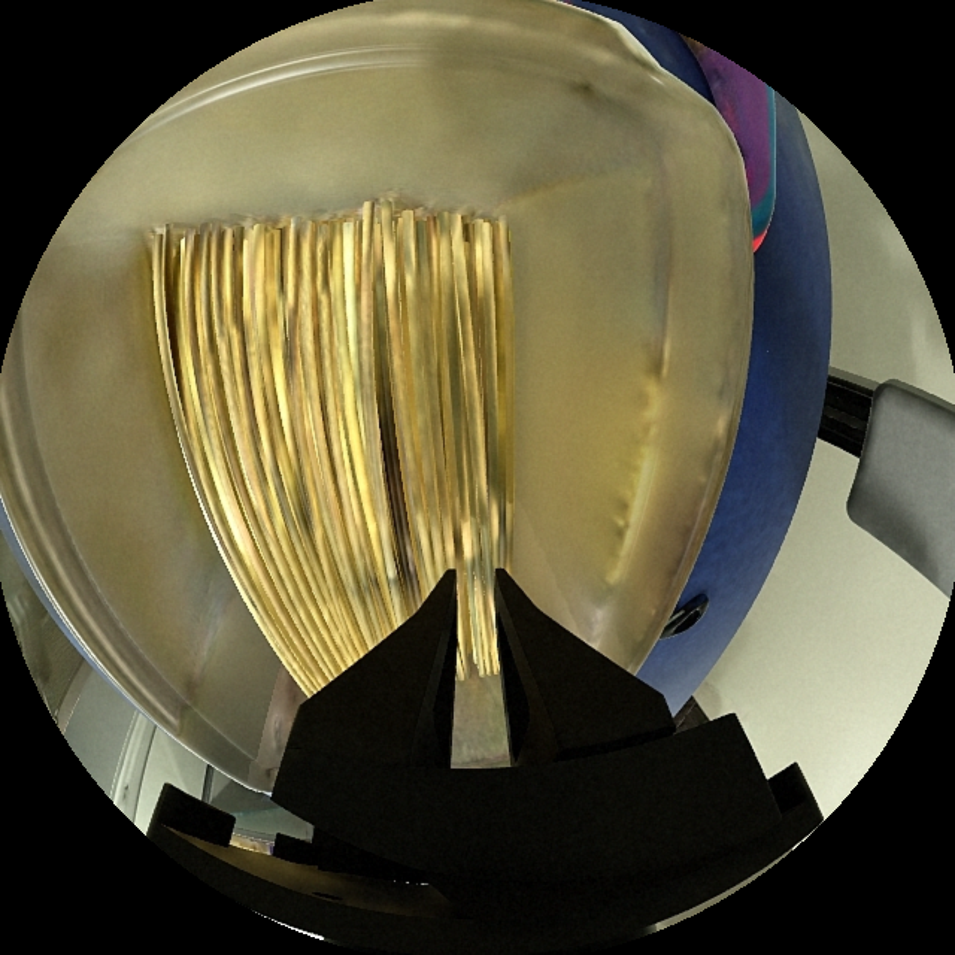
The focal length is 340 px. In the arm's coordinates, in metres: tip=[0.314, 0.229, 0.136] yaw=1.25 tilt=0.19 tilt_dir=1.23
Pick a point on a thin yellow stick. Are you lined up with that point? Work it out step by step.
Thin yellow stick: at (460, 258)
Going straight down, the gripper lands at: (456, 521)
Offset right in the picture ≈ 0.001 m
Offset up in the picture ≈ 0.106 m
Picture right, in the arm's axes = (cos(yaw), sin(yaw)) = (cos(1.25), sin(1.25)) = (0.315, 0.949)
Picture up, in the arm's axes = (-sin(yaw), cos(yaw)) = (-0.949, 0.315)
Move = offset right × picture right + offset up × picture up = 0.001 × (0.315, 0.949) + 0.106 × (-0.949, 0.315) = (-0.100, 0.034) m
Goal = tip + move = (0.314, 0.229) + (-0.100, 0.034) = (0.214, 0.263) m
Distance to move = √((-0.100)² + 0.034²) = 0.106 m
Lined up (within 0.02 m)? 0.106 ≥ 0.02, so no
